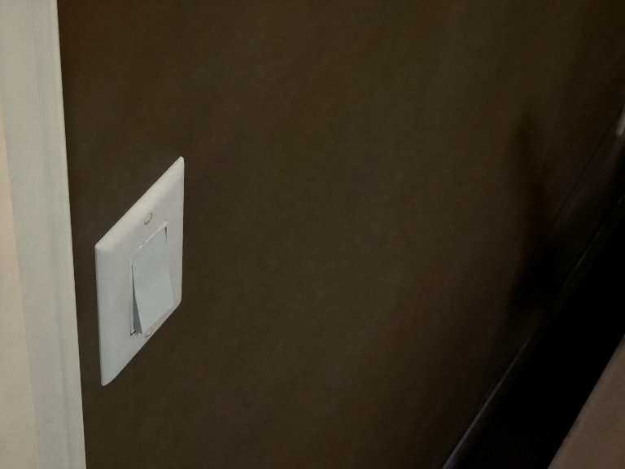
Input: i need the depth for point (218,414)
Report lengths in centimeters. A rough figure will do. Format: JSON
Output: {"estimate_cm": 104}
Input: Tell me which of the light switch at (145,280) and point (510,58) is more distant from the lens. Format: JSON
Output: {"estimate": "point (510,58)"}
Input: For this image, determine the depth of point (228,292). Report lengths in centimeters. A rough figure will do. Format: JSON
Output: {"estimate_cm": 95}
